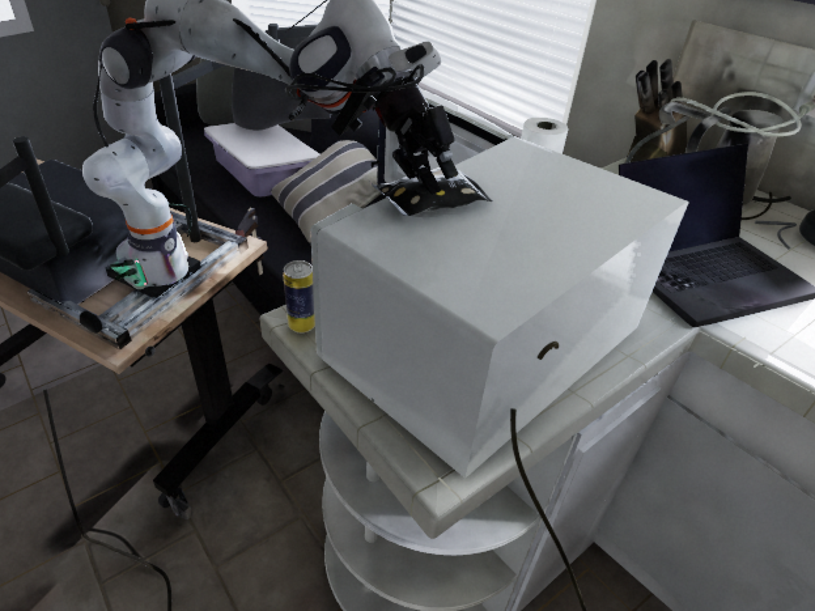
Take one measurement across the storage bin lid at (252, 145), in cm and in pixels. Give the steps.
Physical span ≈ 41.7 cm
Endpoints: (218, 145), (311, 147)
Span in the image = √((311 − 218)² + (147 − 145)²) = 93 px
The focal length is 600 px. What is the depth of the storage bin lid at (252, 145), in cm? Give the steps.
Distance = focal length × physical span ÷ span in the image = 600 × 41.7 ÷ 93 = 269.0 cm
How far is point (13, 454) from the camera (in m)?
2.125
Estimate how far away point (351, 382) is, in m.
1.088
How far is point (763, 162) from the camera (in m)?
1.489
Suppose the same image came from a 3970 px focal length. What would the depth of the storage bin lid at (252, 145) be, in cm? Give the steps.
Distance = focal length × physical span ÷ span in the image = 3970 × 41.7 ÷ 93 = 1780.1 cm
